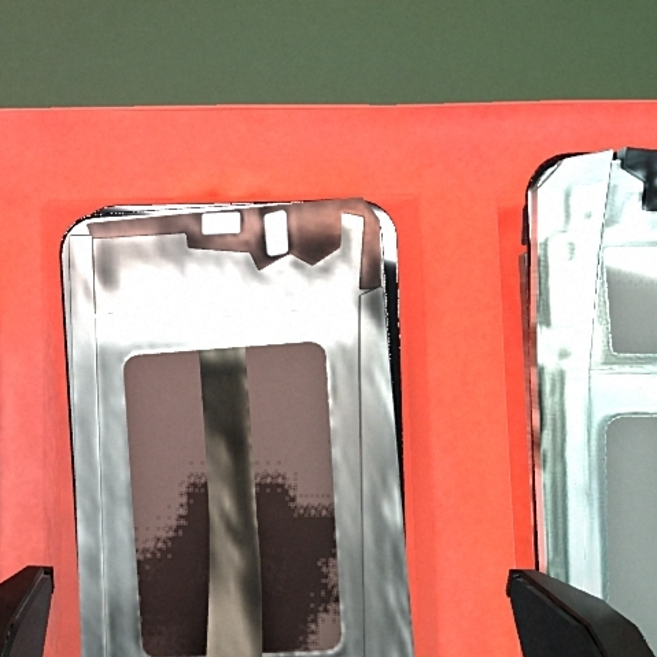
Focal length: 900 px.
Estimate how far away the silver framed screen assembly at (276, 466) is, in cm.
19.7
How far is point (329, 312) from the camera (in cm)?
19.8
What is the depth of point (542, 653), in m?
0.145
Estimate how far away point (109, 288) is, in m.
0.199
